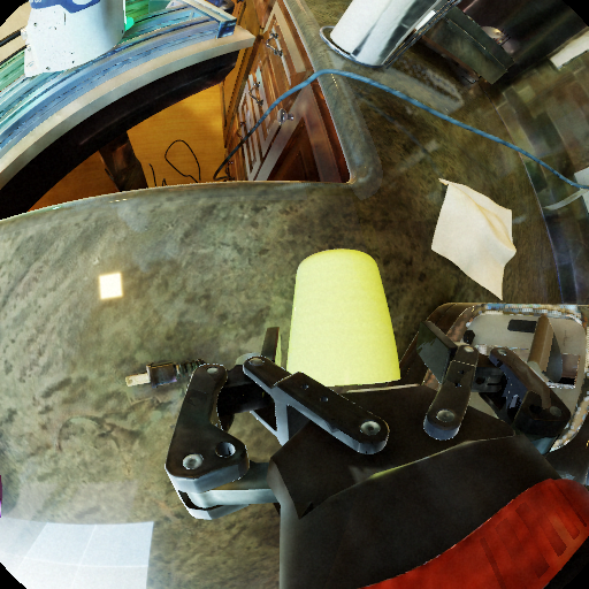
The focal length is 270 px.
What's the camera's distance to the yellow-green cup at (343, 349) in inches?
About 6 inches
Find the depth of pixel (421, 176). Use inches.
About 12 inches
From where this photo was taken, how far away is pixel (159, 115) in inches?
About 43 inches
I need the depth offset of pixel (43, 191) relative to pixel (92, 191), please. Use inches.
About -24 inches
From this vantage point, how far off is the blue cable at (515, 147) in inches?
About 12 inches
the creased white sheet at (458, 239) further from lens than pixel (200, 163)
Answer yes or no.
No
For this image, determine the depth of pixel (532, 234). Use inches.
About 17 inches
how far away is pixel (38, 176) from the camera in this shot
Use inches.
About 11 inches
